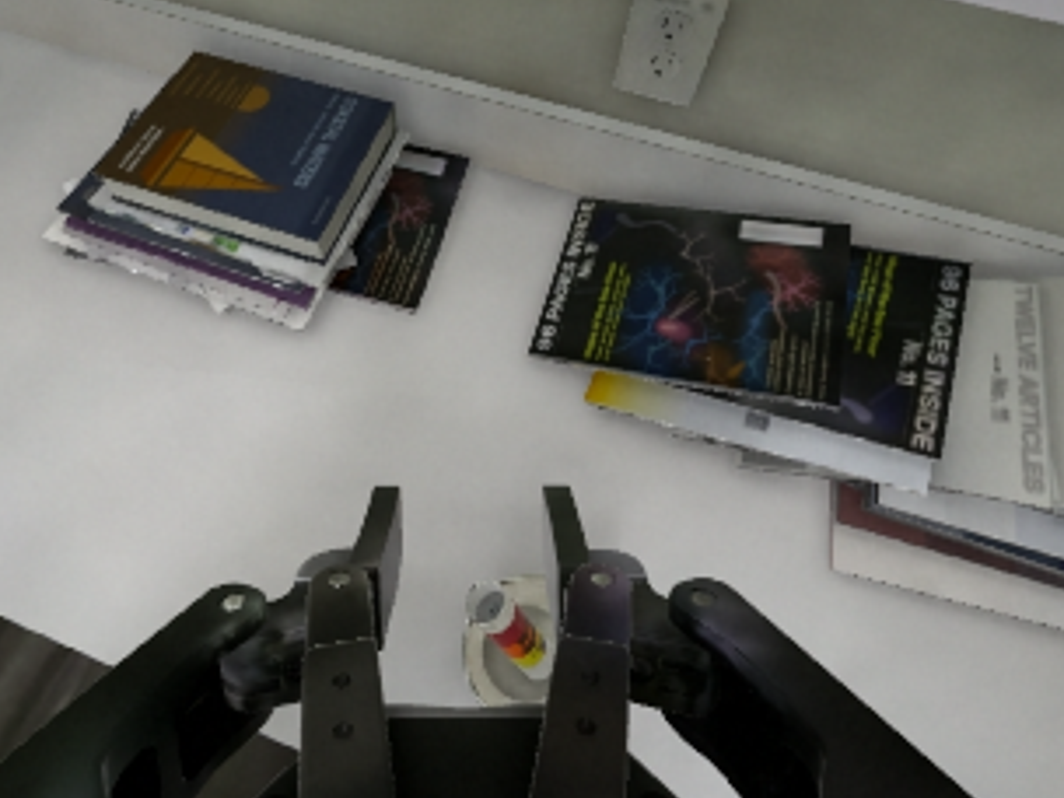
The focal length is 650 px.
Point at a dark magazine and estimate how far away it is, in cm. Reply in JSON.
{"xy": [729, 327], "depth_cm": 59.5}
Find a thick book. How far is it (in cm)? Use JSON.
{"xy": [278, 141], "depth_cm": 65.9}
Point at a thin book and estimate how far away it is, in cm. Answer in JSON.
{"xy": [159, 222], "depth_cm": 65.5}
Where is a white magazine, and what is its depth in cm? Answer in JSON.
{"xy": [1006, 313], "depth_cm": 56.0}
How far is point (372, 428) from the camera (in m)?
0.601
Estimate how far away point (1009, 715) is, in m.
0.498
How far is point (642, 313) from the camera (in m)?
0.626
